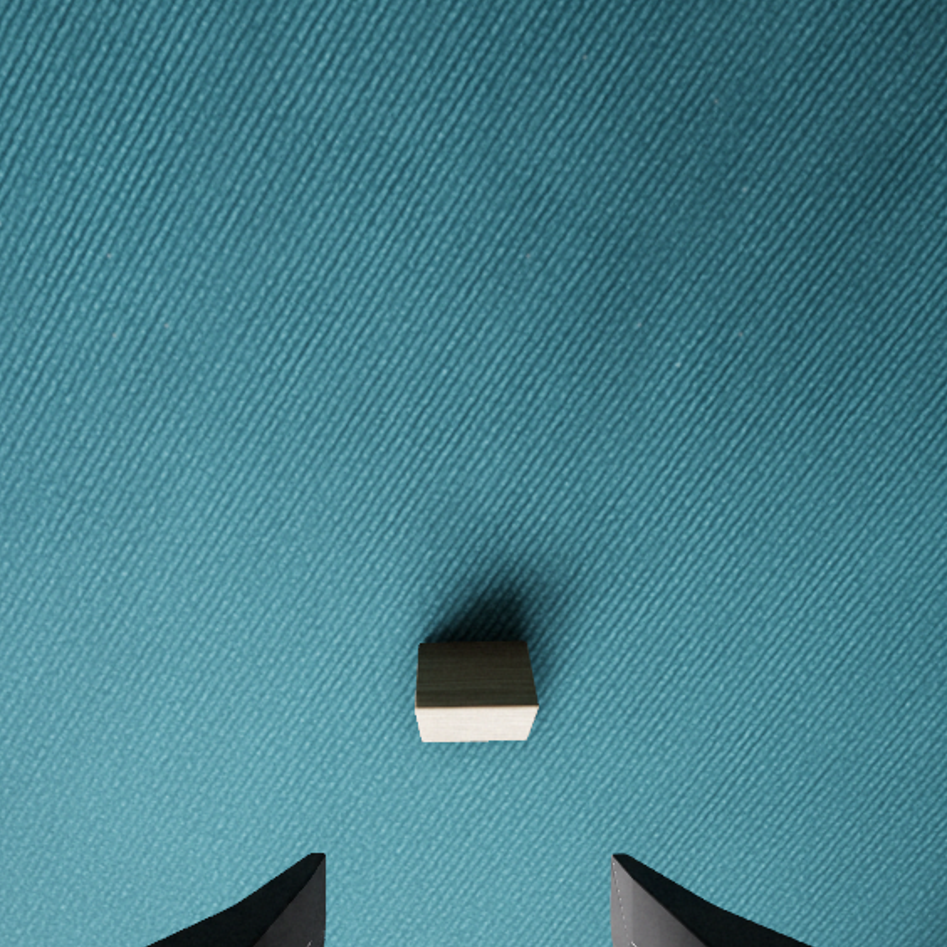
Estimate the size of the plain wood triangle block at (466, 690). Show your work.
Real span ≈ 2.7 cm
Endpoints: (415, 692), (535, 689)
Span in the image = sqrt((535 - 415)^2 + (692 - 689)^2) = 120 px
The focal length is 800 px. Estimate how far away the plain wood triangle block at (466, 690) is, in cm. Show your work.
Depth = focal length * real span / span in the image = 800 * 2.7 / 120 = 18.0 cm
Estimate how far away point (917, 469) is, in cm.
19.5
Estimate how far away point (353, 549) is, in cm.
19.9
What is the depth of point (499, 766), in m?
0.211
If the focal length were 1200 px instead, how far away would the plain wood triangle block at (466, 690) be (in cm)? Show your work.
Depth = focal length * real span / span in the image = 1200 * 2.7 / 120 = 27.0 cm
